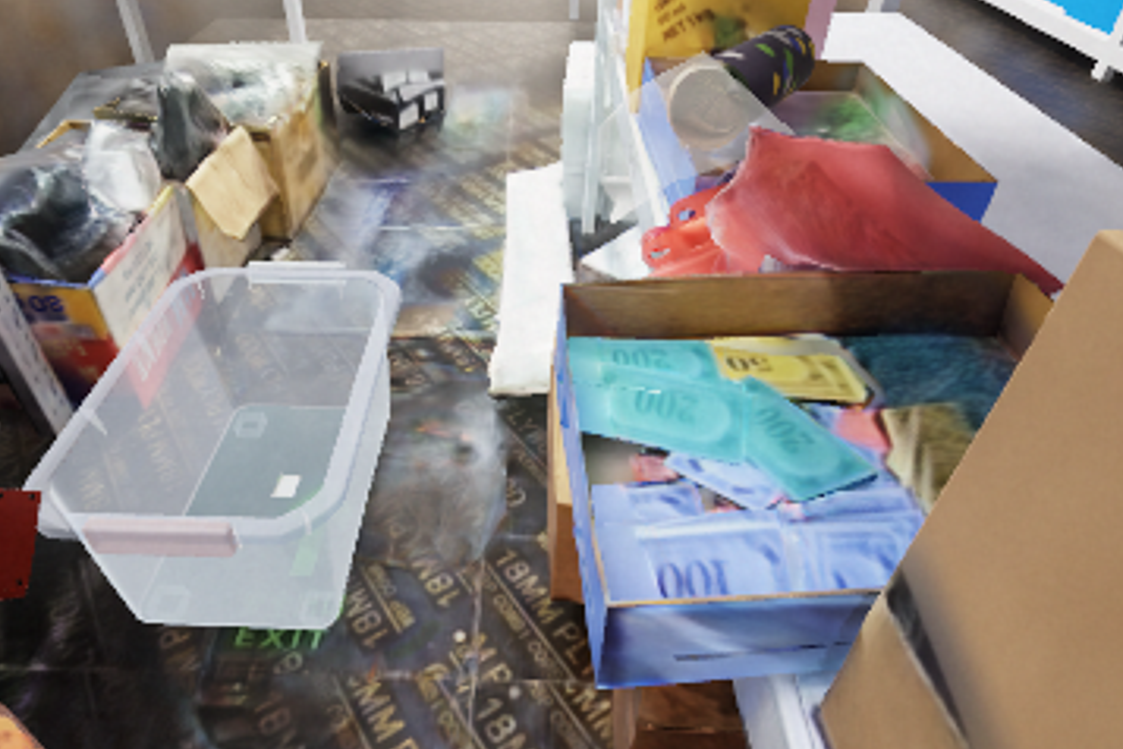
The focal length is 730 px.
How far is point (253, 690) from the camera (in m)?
0.760
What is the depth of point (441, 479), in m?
0.986
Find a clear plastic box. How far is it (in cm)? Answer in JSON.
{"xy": [209, 407], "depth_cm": 98.5}
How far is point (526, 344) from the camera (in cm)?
109.1
